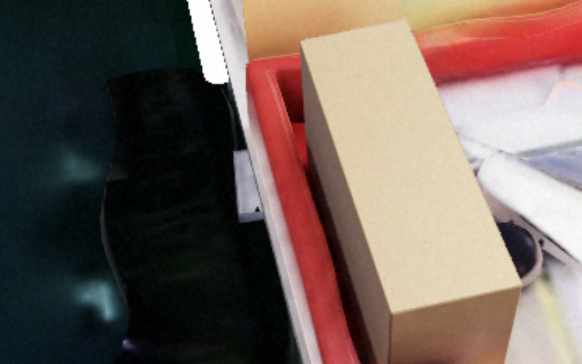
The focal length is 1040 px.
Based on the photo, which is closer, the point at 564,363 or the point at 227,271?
the point at 564,363

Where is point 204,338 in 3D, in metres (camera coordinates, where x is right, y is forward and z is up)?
(-0.110, 1.314, -0.199)

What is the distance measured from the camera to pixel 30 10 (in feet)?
5.753

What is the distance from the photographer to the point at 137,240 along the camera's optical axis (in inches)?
55.63

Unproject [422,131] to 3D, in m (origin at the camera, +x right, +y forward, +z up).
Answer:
(0.072, 0.571, 0.028)

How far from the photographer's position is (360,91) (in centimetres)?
59.2

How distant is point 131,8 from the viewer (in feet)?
5.719

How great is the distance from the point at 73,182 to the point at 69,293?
0.193 meters

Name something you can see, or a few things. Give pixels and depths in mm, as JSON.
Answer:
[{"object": "brown carton", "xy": [461, 285], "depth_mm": 508}]

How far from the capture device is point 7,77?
1.657 meters

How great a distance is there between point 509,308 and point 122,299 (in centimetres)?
93.2

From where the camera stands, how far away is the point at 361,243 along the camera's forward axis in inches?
21.38

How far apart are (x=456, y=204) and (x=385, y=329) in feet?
0.243

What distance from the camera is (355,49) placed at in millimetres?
613

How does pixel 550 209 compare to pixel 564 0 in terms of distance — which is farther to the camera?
pixel 564 0

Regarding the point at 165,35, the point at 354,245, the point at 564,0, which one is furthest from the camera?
the point at 165,35

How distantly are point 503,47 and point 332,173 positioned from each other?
0.184 metres

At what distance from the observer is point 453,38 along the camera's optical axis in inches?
27.80
